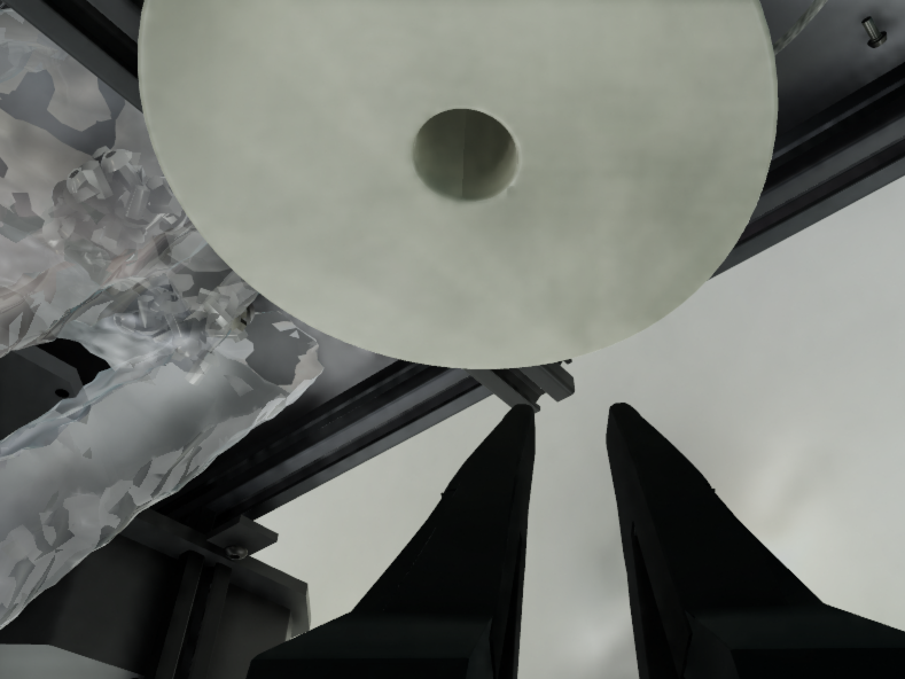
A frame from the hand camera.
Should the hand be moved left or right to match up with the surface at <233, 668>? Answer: left
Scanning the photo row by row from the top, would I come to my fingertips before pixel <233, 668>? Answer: yep
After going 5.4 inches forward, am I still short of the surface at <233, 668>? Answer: nope
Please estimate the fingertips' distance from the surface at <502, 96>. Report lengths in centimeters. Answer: around 6.8 centimeters
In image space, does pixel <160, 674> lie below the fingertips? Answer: yep
